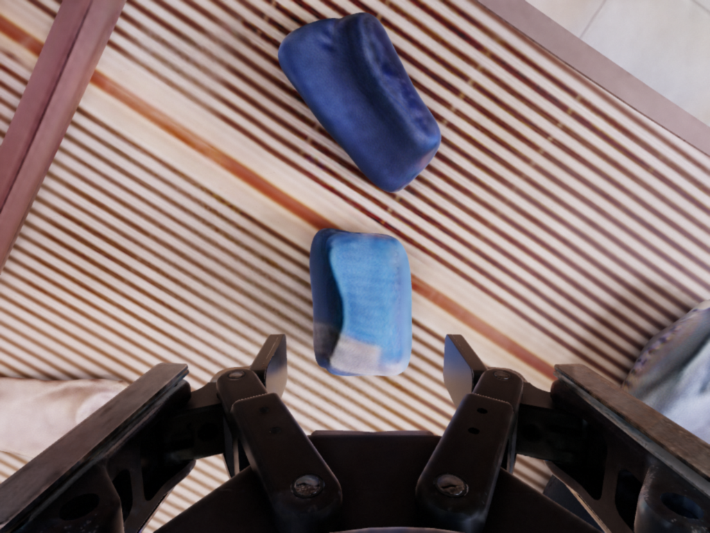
1. Is it the point at column 7, row 334 or the navy blue rolled socks seen at column 367, row 123 that's farther from the camera?
The point at column 7, row 334.
2. I'm wondering how far the point at column 283, row 490 is from the bright blue rolled socks seen at column 377, row 329. Report lengths in centimeters.
12.9 centimeters.
3. need distance the point at column 381, row 0 to the navy blue rolled socks seen at column 367, row 123
Report lengths in centimeters.
7.8 centimeters.
4. how far away is the point at column 283, row 490 from the camera in this shot
Report lengths in centimeters.
6.6 centimeters.
5. depth of the point at column 235, row 60
Report lengths in centimeters.
21.0 centimeters.
6. Looking at this photo, what's the depth of the point at column 127, row 173 in centimeters?
22.3 centimeters.
7. I need the actual distance from the point at column 127, row 173 to the point at column 235, row 60, not the on-screen one. Report lengths in centimeters.
9.0 centimeters.
